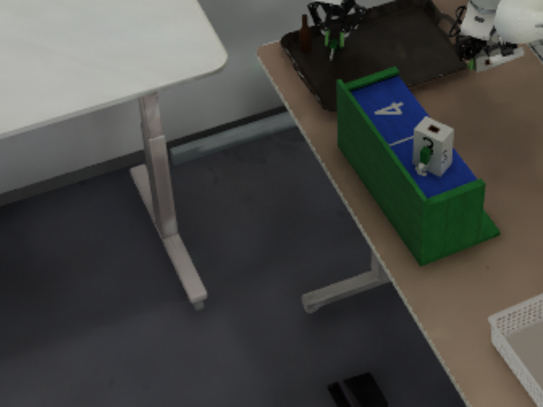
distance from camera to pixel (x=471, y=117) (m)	3.21
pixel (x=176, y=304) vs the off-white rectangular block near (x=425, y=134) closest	off-white rectangular block near (x=425, y=134)
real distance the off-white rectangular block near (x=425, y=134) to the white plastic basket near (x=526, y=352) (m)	0.47
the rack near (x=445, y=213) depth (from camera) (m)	2.84
